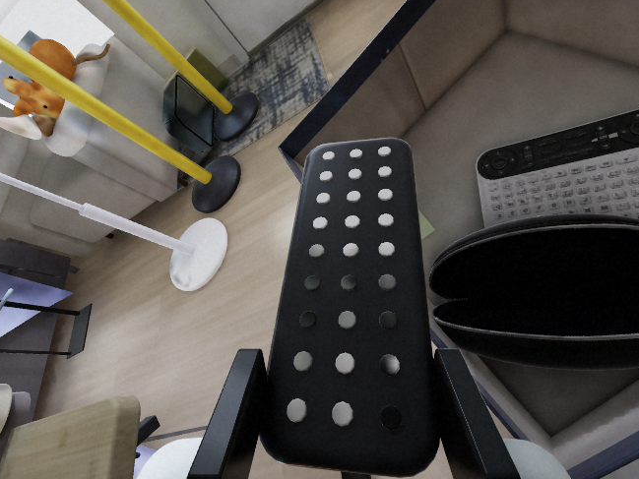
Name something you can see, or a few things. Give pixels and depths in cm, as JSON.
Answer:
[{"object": "black case", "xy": [559, 316], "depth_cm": 20.6}, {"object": "yellow barrier post", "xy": [204, 199], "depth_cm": 159.5}, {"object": "white floor lamp", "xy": [192, 269], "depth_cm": 144.0}]

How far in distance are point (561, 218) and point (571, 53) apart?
21.1 centimetres

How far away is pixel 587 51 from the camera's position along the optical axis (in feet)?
0.87

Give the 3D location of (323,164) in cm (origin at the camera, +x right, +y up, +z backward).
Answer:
(0.3, 3.7, -14.8)

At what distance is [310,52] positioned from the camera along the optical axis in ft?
5.50

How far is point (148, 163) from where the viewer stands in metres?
1.53

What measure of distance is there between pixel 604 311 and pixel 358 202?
203mm

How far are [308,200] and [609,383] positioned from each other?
23.9 cm

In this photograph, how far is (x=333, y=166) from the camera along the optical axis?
14.6 cm

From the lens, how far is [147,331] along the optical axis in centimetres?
150.1

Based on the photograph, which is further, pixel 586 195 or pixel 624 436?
pixel 586 195

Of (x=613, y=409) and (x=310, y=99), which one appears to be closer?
(x=613, y=409)

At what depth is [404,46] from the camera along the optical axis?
0.931ft

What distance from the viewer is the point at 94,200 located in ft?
5.20

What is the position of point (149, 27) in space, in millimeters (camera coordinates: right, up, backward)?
(-744, 940, -1369)

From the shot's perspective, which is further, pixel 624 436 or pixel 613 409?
pixel 613 409

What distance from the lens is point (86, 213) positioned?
1124 mm

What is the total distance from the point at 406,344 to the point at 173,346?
59.25 inches
